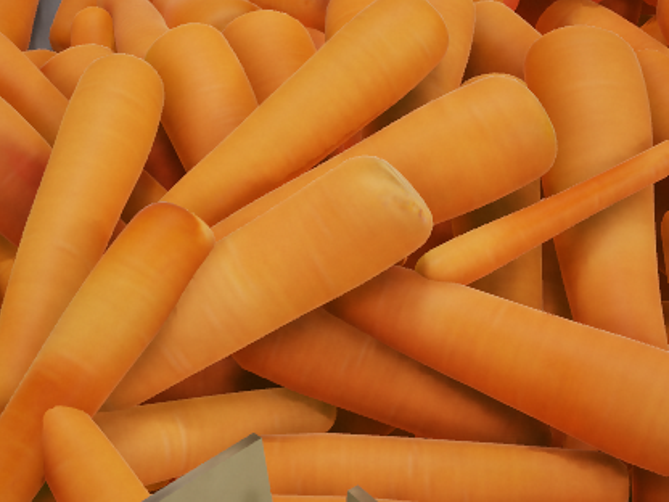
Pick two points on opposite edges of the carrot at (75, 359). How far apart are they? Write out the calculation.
Real span ≈ 3.1 cm
Endpoints: (46, 340), (115, 386)
Span in pixels = √((115 − 46)² + (386 − 340)²) = 83 px
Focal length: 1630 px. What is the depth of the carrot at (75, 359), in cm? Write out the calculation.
Depth = focal length × real span ÷ span in pixels = 1630 × 3.1 ÷ 83 = 60.9 cm
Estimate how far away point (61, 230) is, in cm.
66.5
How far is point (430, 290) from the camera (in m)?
0.649
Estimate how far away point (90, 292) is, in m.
0.615
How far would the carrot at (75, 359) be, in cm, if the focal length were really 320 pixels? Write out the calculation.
Depth = focal length × real span ÷ span in pixels = 320 × 3.1 ÷ 83 = 12.0 cm
